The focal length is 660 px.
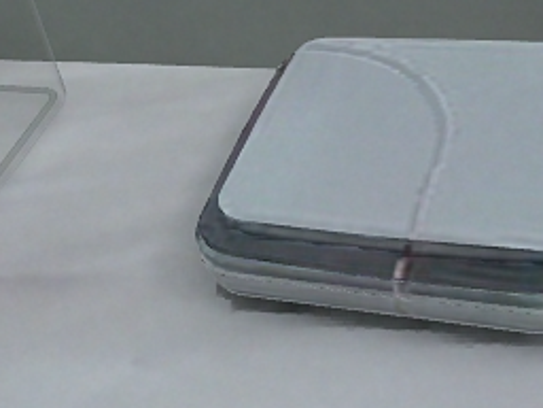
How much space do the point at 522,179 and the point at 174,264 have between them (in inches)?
4.36

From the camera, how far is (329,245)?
0.185m

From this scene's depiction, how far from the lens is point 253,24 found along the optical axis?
113.2 centimetres

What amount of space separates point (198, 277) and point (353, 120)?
72 mm

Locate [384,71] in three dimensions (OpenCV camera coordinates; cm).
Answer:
(4.0, -4.6, 23.9)

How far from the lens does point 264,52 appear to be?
3.806 feet

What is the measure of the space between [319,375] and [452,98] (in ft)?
0.336

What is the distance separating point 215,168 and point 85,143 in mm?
62

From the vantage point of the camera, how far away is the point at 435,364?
0.175 m

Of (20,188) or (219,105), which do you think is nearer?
(20,188)

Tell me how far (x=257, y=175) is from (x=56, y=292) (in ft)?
0.253

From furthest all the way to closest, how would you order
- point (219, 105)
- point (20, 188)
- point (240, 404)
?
point (219, 105) → point (20, 188) → point (240, 404)

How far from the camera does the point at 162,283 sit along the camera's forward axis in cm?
21.3

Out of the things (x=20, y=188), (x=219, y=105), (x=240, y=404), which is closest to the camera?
(x=240, y=404)

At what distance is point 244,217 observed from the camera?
0.190 meters

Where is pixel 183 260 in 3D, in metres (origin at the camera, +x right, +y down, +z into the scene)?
(-0.029, 0.019, 0.220)

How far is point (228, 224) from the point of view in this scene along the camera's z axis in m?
0.198

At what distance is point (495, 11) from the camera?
3.249 feet

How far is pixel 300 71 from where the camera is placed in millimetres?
247

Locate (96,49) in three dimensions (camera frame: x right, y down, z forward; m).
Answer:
(-0.323, -0.282, 1.273)

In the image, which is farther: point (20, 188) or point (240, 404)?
point (20, 188)

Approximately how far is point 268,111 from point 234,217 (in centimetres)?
5.3
